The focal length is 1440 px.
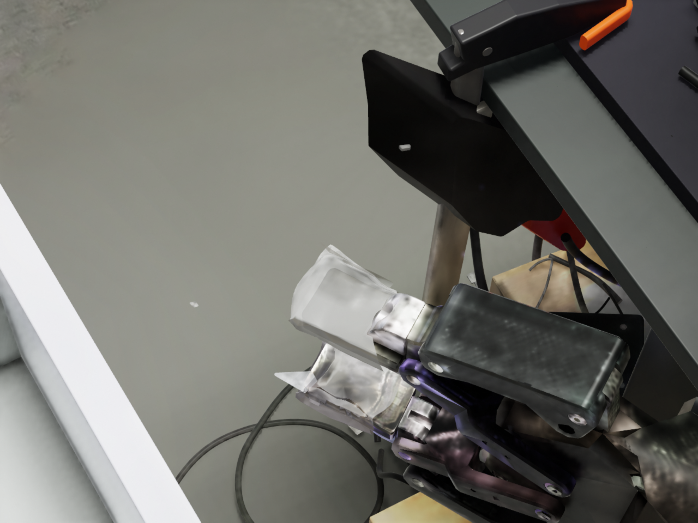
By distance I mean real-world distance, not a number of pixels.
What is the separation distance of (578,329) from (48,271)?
0.25m

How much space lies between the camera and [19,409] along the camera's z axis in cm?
66.8

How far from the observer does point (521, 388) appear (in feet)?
1.40

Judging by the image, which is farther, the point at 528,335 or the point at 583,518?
the point at 583,518

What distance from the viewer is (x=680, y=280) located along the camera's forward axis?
695 mm

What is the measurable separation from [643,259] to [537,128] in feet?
0.30

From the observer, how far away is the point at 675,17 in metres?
0.77

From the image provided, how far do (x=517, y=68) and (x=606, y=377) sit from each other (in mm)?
370

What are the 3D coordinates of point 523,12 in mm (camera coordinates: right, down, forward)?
(87, -125, 723)

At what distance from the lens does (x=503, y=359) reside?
1.412 feet

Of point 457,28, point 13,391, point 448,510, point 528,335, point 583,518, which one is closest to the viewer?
point 528,335

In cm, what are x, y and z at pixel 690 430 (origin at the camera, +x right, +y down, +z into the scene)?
(10.7, 5.3, 45.2)

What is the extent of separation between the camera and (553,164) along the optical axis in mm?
731

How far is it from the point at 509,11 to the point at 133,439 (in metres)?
0.31

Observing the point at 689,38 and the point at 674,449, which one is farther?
the point at 689,38

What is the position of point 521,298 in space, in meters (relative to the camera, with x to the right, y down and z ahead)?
(0.175, 0.037, 1.465)

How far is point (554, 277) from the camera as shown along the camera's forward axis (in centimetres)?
147.9

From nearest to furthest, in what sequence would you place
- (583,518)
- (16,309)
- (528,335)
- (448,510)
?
1. (528,335)
2. (583,518)
3. (16,309)
4. (448,510)

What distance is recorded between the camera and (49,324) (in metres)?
0.57

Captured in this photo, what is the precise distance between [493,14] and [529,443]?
0.32 m

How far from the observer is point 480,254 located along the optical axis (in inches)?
55.86

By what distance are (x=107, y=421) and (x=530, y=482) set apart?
6.59 inches

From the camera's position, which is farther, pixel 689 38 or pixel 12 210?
pixel 689 38
